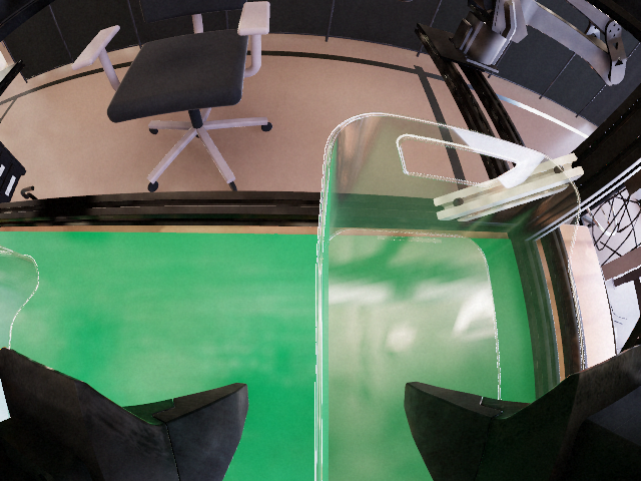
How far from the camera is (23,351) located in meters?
0.135

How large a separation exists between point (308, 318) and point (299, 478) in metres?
0.114

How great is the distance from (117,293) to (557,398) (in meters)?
0.239

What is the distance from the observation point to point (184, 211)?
0.620ft

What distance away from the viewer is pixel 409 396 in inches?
3.31

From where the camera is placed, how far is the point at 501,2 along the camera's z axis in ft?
0.641

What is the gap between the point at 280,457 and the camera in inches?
5.79

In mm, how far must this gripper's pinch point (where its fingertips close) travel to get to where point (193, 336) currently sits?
120

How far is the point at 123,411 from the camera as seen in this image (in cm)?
3.3

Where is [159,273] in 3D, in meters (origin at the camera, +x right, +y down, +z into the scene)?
(-0.118, 0.024, 0.185)

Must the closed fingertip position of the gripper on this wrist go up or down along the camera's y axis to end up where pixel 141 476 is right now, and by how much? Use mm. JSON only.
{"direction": "up", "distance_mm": 16}

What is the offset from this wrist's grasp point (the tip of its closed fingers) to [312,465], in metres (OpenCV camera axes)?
(-0.007, 0.090, 0.056)

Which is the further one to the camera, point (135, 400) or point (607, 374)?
point (135, 400)

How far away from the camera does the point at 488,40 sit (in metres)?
0.261

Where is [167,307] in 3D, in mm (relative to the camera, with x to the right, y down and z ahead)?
(-107, 47, 177)

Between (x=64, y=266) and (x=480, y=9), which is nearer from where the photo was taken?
(x=64, y=266)

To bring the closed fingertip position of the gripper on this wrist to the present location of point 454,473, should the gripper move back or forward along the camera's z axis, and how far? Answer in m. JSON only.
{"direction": "back", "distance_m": 0.042}

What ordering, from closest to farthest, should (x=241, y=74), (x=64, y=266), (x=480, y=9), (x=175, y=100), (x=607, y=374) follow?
(x=607, y=374) < (x=64, y=266) < (x=480, y=9) < (x=175, y=100) < (x=241, y=74)

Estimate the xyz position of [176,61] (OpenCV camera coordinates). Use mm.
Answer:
(-511, -636, 785)

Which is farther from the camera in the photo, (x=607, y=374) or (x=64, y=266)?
(x=64, y=266)

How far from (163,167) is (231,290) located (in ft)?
3.703

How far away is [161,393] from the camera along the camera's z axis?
6.00 inches

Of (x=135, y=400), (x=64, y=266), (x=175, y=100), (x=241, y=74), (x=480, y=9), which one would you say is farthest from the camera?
(x=241, y=74)

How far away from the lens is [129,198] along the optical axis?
0.187 meters

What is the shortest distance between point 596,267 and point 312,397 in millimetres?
384

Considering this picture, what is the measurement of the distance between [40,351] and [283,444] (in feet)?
0.695
